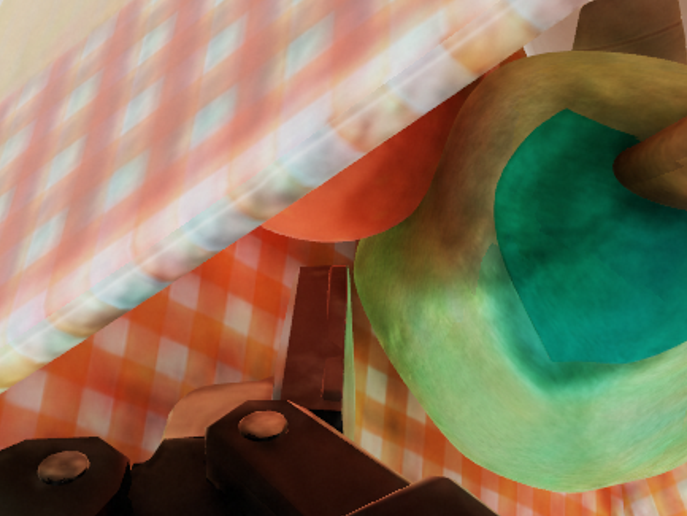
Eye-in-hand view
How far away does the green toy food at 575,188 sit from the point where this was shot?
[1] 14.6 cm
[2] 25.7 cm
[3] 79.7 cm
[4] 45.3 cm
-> 1
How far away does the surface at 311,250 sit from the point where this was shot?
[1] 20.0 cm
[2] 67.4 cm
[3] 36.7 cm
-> 1
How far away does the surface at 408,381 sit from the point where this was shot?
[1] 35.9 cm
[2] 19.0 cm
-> 2
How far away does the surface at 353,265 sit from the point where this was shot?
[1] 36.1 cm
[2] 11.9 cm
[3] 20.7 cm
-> 3
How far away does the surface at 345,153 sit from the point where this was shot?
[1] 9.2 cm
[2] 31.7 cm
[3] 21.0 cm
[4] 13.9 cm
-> 1
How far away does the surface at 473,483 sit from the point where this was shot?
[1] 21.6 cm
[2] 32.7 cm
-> 1
